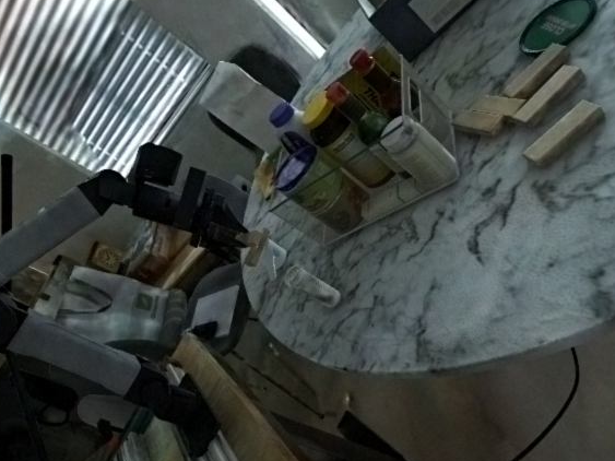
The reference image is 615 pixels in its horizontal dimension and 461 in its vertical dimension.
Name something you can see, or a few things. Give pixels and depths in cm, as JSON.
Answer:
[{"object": "clear plastic bin", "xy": [358, 197], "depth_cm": 61.9}]

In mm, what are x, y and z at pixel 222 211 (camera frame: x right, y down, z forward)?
(-144, -32, 698)

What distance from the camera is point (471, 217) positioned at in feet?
1.75

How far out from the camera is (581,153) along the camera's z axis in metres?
0.48

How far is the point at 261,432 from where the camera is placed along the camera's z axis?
648mm

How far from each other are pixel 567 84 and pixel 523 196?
0.459 feet

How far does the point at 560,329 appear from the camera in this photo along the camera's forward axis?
396 millimetres

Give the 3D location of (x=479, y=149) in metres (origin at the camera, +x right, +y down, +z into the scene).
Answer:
(0.221, -0.105, 0.586)

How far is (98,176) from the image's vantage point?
24.15 inches

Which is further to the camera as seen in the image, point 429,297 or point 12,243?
point 12,243

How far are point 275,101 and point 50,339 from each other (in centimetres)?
69.5

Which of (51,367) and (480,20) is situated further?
(51,367)

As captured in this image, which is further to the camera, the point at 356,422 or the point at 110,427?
the point at 356,422

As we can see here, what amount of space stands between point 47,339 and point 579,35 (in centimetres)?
82.1

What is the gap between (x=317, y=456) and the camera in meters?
0.82

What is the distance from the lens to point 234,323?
1.43m

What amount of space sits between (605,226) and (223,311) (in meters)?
1.24

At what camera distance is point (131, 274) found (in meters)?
2.22
